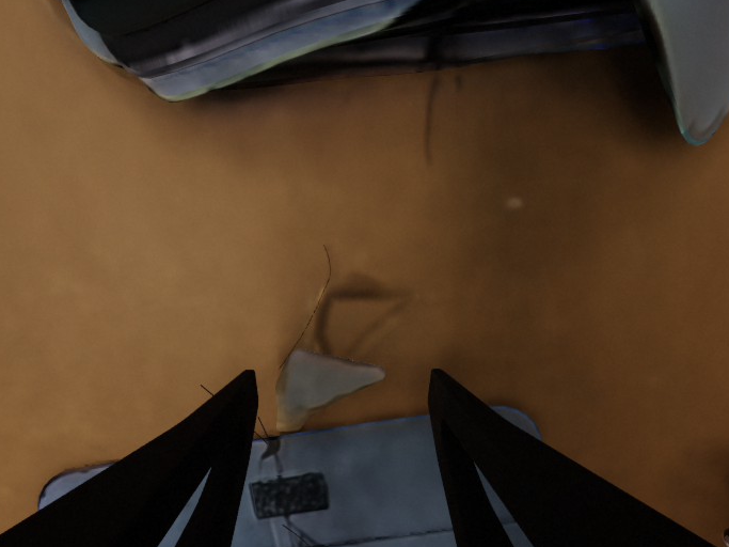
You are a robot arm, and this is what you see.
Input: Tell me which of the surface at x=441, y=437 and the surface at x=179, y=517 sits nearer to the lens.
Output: The surface at x=441, y=437.
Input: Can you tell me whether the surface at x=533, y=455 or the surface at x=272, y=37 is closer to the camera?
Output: The surface at x=533, y=455.
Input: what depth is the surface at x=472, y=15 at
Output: ~10 centimetres.
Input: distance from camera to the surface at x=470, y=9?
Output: ~10 centimetres.
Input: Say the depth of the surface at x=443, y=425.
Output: ~10 centimetres.
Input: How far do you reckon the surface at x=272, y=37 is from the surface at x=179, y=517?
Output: ~17 centimetres.
